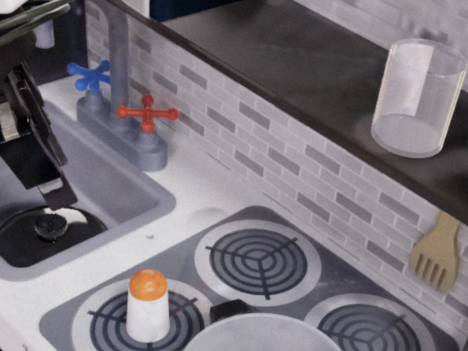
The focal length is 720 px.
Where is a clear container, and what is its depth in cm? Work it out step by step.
Position in the image: (418, 63)
Edges: (400, 155), (433, 40)
Size in pixels = sqrt((433 - 400)**2 + (155 - 40)**2) = 120 px
Physical size ~ 7.5 cm
Distance = focal length * physical size / size in pixels = 720 * 7.5 / 120 = 45.0 cm
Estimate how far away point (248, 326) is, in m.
0.54
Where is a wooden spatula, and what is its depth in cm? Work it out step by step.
Position in the image: (443, 264)
Edges: (421, 238), (459, 263)
Size in pixels = sqrt((459 - 421)**2 + (263 - 238)**2) = 45 px
Physical size ~ 3.8 cm
Distance = focal length * physical size / size in pixels = 720 * 3.8 / 45 = 60.8 cm
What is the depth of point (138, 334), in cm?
57.2
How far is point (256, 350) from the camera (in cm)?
56.1
